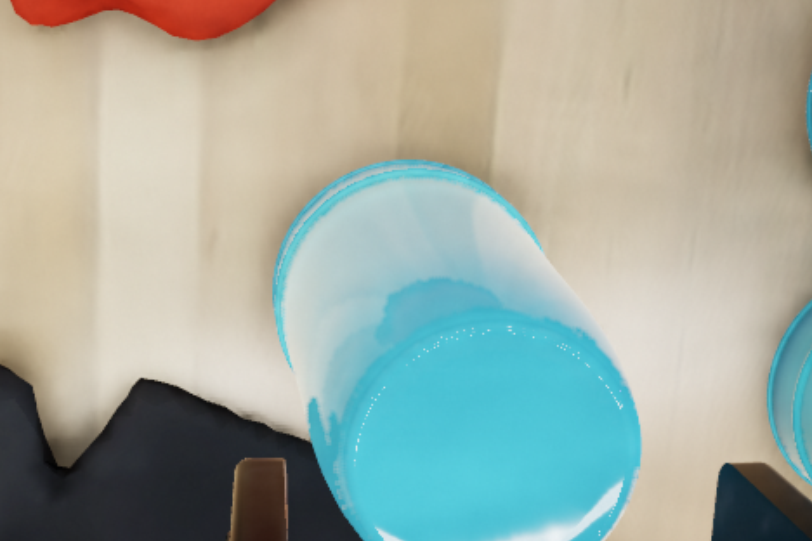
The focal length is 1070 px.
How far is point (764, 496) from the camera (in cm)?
14.6
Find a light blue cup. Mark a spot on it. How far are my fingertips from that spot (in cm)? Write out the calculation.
Where the fingertips would meet: at (492, 499), depth: about 16.7 cm
Light blue cup: at (431, 273), depth: about 19.1 cm
Forward = object depth - fingertip depth = 19.1 - 16.7 = 2.4 cm
Right of the fingertips: about -0.7 cm
Down from the fingertips: about -3.5 cm
Straight-line distance = sqrt(forward^2 + right^2 + down^2) = sqrt(2.4^2 + (-0.7)^2 + (-3.5)^2) = 4.3 cm
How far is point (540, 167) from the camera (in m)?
0.29
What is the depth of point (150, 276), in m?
0.29
